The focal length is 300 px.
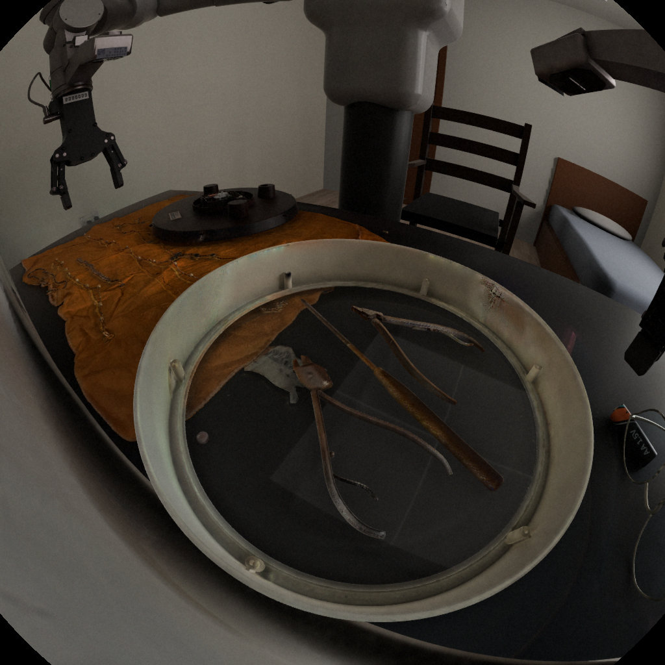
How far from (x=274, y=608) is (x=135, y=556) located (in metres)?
0.117

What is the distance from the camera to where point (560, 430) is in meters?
0.122

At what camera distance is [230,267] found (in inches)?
7.02

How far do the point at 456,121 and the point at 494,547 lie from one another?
6.217 ft

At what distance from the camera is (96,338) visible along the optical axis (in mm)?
176

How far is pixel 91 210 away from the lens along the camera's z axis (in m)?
1.184

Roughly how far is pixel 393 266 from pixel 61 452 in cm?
23.9

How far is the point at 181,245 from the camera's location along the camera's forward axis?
0.999ft

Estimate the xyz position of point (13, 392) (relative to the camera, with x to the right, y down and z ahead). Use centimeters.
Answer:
(-13.1, 2.5, 7.1)

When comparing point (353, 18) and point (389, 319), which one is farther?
point (353, 18)

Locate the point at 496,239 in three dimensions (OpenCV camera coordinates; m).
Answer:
(0.713, -0.405, 1.128)

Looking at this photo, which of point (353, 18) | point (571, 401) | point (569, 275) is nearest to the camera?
point (571, 401)

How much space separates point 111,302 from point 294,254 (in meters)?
0.170

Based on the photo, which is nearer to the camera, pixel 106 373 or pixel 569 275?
pixel 106 373

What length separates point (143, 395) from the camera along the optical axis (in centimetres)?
10.4

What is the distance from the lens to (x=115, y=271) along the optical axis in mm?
256

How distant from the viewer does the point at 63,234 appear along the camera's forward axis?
108.0cm
